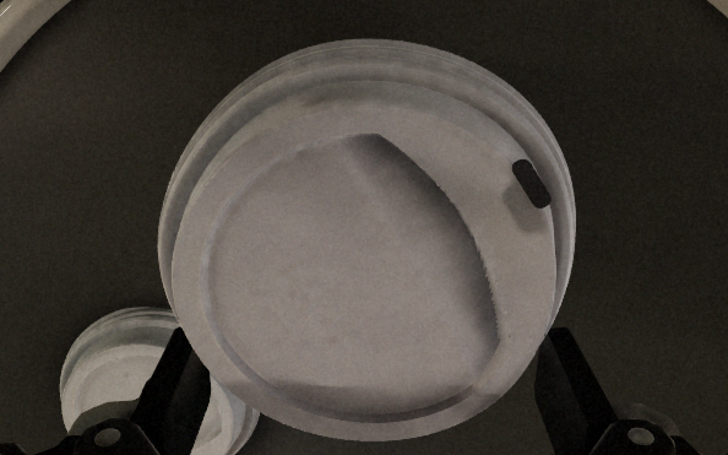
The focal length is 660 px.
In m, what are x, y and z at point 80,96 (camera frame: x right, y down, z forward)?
(-0.112, -0.052, 0.260)

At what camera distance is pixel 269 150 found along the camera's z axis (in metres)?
0.12

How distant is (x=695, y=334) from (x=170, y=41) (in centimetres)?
25.4

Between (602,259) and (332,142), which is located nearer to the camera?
(332,142)

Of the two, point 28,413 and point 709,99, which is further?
point 28,413

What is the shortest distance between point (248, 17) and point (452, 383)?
0.17m

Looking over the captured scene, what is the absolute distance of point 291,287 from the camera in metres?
0.13

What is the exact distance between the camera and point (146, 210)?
10.90 inches

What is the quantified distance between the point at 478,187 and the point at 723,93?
179mm

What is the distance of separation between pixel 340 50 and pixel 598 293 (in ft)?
0.65

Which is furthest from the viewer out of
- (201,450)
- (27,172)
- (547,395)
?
(201,450)

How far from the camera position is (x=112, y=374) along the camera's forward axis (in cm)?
28.6

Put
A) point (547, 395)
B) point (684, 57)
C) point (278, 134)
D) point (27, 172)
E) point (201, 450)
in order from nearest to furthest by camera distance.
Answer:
point (278, 134), point (547, 395), point (684, 57), point (27, 172), point (201, 450)

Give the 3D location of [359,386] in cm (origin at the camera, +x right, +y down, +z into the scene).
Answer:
(-0.1, 3.5, 14.2)

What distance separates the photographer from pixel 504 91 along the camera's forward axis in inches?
5.31

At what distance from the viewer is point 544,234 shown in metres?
0.13

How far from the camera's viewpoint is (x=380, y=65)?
5.01 inches

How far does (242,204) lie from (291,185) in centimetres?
1.0

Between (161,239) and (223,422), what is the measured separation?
0.17 meters

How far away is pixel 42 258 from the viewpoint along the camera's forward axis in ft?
0.94

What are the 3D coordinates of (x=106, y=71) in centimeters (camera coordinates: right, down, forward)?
(-10.0, -6.0, 25.6)

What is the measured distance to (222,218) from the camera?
128mm
